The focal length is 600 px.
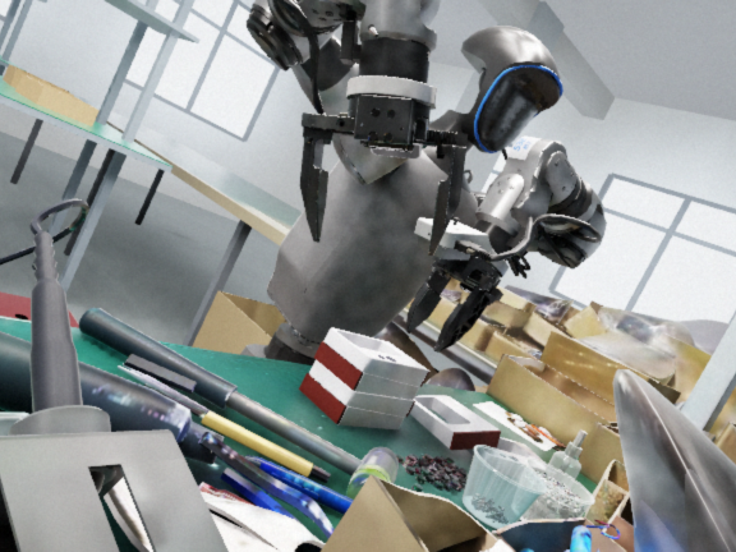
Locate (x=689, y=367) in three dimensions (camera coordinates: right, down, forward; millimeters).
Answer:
(670, 190, 1251)

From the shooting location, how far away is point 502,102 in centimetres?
73.7

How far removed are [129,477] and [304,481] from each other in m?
0.21

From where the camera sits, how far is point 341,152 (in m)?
0.67

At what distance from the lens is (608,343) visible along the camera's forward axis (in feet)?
4.18

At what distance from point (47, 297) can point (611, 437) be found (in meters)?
0.76

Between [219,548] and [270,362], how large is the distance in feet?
1.45

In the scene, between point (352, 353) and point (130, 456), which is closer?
point (130, 456)

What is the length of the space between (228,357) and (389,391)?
16.7 centimetres

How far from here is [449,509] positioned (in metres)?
0.31

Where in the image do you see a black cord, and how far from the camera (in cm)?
(0,261), 40.9 cm

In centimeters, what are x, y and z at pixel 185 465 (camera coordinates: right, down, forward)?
(-7.3, 7.6, 24.0)

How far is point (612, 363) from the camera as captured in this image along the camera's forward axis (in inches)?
42.88

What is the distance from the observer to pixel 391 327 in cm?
173.8

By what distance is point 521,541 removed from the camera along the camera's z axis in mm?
410

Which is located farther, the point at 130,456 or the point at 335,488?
the point at 335,488

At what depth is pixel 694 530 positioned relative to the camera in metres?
0.22

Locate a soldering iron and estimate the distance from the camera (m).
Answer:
(49, 303), 0.263 m

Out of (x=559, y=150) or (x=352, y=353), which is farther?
(x=559, y=150)
